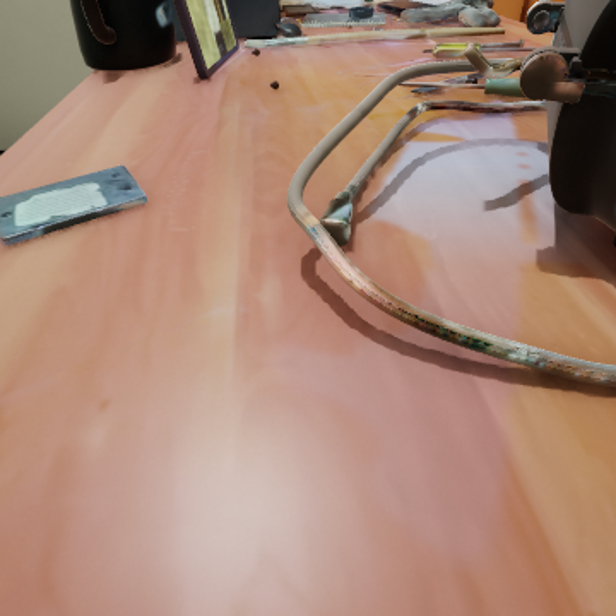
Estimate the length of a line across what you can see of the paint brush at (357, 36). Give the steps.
True size ≈ 34.1 cm
Edges: (244, 43), (506, 29)
Apparent size = √((506 − 244)² + (43 − 29)²) = 262 px
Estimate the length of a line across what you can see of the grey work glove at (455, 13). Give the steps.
True size ≈ 13.2 cm
Edges: (400, 13), (497, 13)
Apparent size = 497 − 400 = 97 px
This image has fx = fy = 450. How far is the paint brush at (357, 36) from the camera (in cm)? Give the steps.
Distance = focal length × true size / apparent size = 450 × 34.1 / 262 = 58.6 cm
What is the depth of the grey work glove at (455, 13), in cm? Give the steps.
Distance = focal length × true size / apparent size = 450 × 13.2 / 97 = 61.2 cm
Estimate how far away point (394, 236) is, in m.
0.23
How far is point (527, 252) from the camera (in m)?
0.22
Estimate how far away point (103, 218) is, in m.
0.26
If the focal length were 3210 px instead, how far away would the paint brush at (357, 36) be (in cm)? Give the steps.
Distance = focal length × true size / apparent size = 3210 × 34.1 / 262 = 417.8 cm
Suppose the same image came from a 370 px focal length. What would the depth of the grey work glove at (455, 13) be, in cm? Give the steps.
Distance = focal length × true size / apparent size = 370 × 13.2 / 97 = 50.4 cm
